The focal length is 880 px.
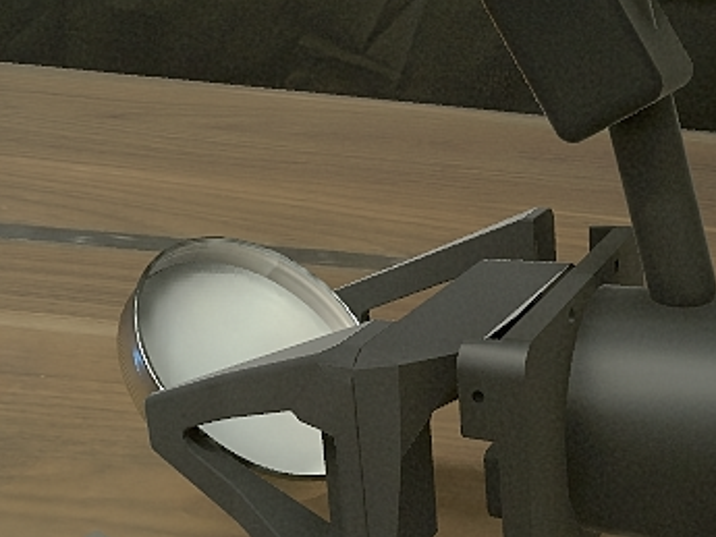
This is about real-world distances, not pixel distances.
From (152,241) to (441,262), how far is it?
26.4 centimetres

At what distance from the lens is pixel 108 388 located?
38.4 cm

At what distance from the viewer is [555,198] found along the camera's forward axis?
591mm

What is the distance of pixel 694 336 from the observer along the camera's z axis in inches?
7.07

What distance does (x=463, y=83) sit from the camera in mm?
793

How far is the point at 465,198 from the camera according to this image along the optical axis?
0.577 m

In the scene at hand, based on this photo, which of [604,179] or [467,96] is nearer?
[604,179]

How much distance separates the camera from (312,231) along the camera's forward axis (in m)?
0.519

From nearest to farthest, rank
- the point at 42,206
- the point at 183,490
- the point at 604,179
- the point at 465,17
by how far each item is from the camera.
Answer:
1. the point at 183,490
2. the point at 42,206
3. the point at 604,179
4. the point at 465,17

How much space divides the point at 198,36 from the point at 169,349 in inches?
23.05

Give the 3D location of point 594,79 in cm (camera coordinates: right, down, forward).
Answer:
(4.5, -3.6, 16.8)

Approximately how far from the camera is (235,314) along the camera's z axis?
270 mm

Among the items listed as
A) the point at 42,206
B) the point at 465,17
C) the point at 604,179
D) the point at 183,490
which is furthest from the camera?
the point at 465,17

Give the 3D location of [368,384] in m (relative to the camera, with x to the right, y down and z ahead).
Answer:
(0.002, 0.021, 0.159)

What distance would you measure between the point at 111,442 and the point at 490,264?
0.210 m

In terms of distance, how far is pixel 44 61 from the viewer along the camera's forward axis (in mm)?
788

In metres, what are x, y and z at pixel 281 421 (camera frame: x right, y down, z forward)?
(-0.022, 0.044, 0.250)

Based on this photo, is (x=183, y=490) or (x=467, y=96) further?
(x=467, y=96)

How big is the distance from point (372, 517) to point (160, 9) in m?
0.680

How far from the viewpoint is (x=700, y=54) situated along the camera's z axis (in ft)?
2.590

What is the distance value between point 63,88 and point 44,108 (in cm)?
4.3

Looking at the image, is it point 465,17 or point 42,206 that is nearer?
point 42,206

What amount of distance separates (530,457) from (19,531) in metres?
0.223
